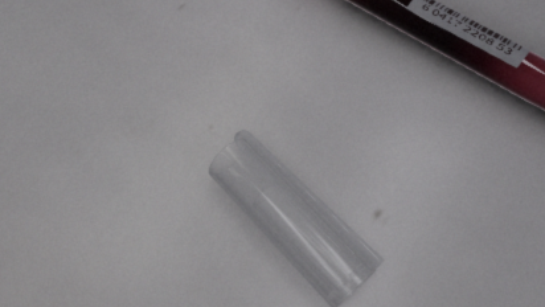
The camera sees the clear cap at x=258, y=176 at a depth of 4.1 inches.
In camera coordinates, the surface at x=214, y=203 has a depth of 4.5 inches.
From the viewpoint of this photo, the surface at x=398, y=187 is 4.7 inches away.
The distance between the lens and the surface at x=201, y=262 is 4.3 inches.
Along the camera's viewing axis, the surface at x=508, y=234 is 4.5 inches out.
The depth of the surface at x=98, y=269 is 4.2 inches.
As far as I can tell, the surface at x=467, y=25 is 5.1 inches from the camera.
Straight-line distance, the surface at x=467, y=25 to the clear cap at x=258, y=176: 2.6 inches.
